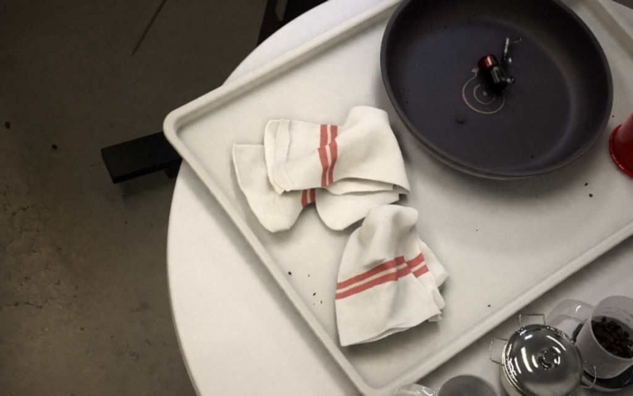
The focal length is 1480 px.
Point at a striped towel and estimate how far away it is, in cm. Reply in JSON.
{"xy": [370, 281], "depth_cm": 176.3}
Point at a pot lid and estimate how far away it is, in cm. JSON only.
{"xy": [546, 372], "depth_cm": 173.8}
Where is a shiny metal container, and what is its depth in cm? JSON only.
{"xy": [504, 358], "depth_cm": 174.9}
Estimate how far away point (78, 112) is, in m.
2.704
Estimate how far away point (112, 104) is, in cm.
272.5
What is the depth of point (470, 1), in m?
2.016
